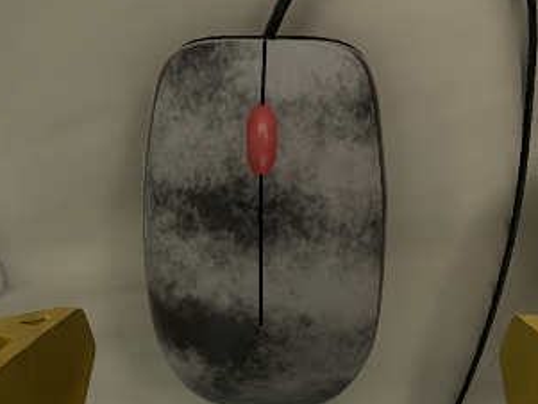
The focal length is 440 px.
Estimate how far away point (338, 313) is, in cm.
9.2
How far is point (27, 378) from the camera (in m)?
0.064
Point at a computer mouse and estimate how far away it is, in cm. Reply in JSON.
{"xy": [301, 240], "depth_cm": 8.8}
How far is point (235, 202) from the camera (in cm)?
8.7
